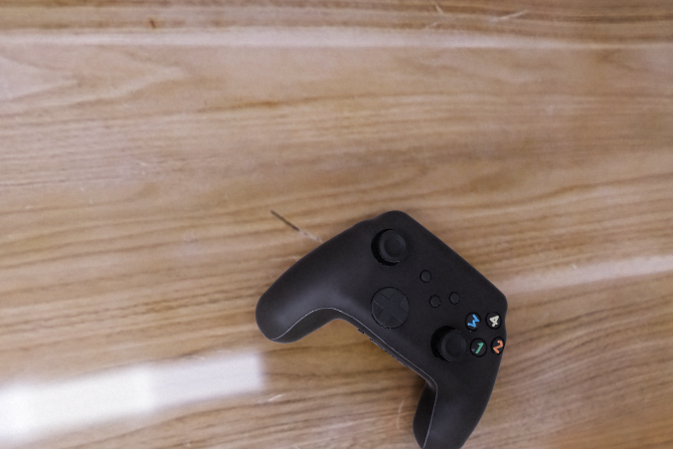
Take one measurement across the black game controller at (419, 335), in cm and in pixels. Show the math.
Real size ≈ 13.7 cm
Edge pixels: (306, 253), (492, 388)
Size in the image = √((492 - 306)² + (388 - 253)²) = 230 px
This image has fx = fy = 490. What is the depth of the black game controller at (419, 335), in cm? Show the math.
Depth = focal length × real size / size in the image = 490 × 13.7 / 230 = 29.2 cm
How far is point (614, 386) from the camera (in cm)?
36.6
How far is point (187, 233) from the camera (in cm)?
28.9
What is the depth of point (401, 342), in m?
0.272
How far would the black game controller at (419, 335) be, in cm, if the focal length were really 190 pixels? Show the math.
Depth = focal length × real size / size in the image = 190 × 13.7 / 230 = 11.3 cm
